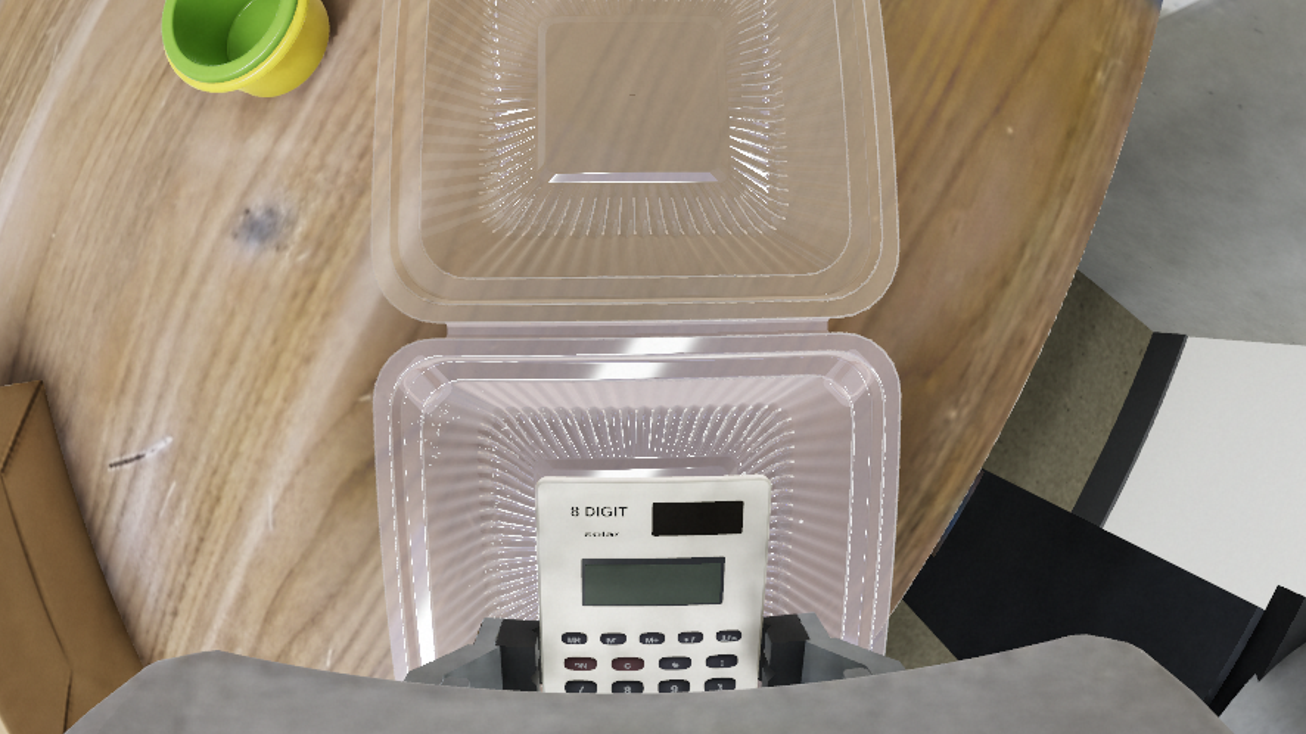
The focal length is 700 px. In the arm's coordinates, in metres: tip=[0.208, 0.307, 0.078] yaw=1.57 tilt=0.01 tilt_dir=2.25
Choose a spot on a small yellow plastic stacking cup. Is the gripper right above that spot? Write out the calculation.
Small yellow plastic stacking cup: at (288, 67)
Spot straight below the gripper: (641, 563)
Offset right in the picture: about -0.115 m
Offset up in the picture: about 0.161 m
Picture right, in the arm's axes = (cos(yaw), sin(yaw)) = (cos(1.57), sin(1.57)) = (0.001, 1.000)
Picture up, in the arm's axes = (-sin(yaw), cos(yaw)) = (-1.000, 0.001)
Move = offset right * picture right + offset up * picture up = -0.115 * (0.001, 1.000) + 0.161 * (-1.000, 0.001) = (-0.161, -0.115) m
New position = tip + move = (0.208, 0.307) + (-0.161, -0.115) = (0.047, 0.192) m
Length of the move = sqrt((-0.161)^2 + (-0.115)^2) = 0.198 m
Lined up (within 0.02 m)? 0.198 >= 0.02, so no
